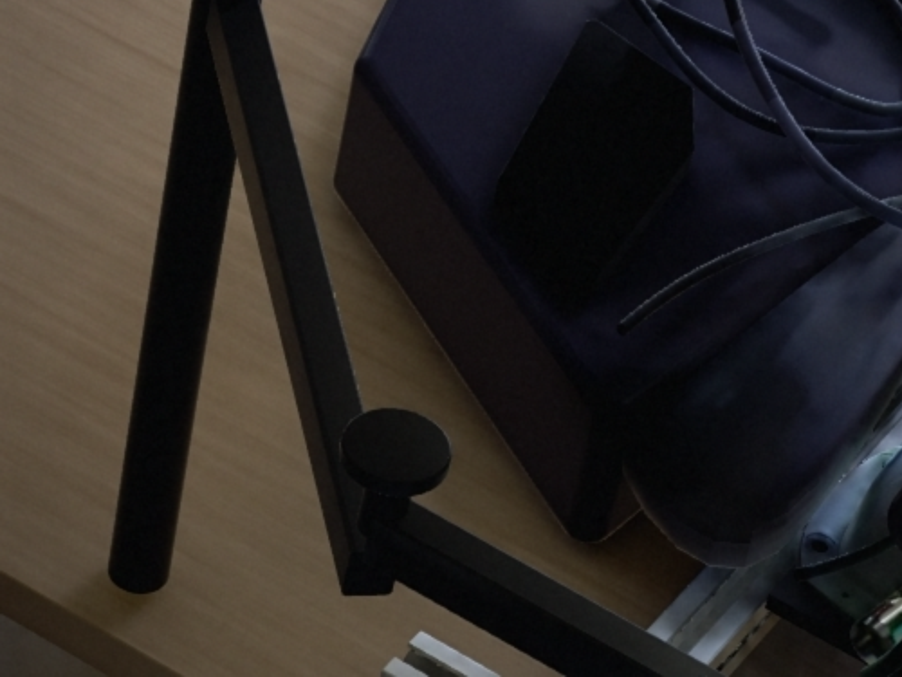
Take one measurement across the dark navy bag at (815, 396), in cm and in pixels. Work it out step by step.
Physical size ≈ 8.8 cm
Endpoints: (747, 328), (863, 444)
Size in the image = sqrt((863 - 747)^2 + (444 - 328)^2) = 164 px
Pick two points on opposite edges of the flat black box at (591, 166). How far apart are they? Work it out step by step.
Physical size ≈ 8.7 cm
Endpoints: (530, 122), (656, 212)
Size in the image = sqrt((656 - 530)^2 + (212 - 122)^2) = 155 px
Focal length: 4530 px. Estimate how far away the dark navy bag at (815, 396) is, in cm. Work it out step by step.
Depth = focal length * physical size / size in the image = 4530 * 8.8 / 164 = 243.1 cm
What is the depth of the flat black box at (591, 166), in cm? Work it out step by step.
Depth = focal length * physical size / size in the image = 4530 * 8.7 / 155 = 254.3 cm
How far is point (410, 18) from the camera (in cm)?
254.8
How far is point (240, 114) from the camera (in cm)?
200.4
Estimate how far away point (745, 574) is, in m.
2.363
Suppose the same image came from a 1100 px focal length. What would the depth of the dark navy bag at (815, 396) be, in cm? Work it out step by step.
Depth = focal length * physical size / size in the image = 1100 * 8.8 / 164 = 59.0 cm
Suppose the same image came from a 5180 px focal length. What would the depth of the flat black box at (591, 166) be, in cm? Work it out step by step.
Depth = focal length * physical size / size in the image = 5180 * 8.7 / 155 = 290.7 cm
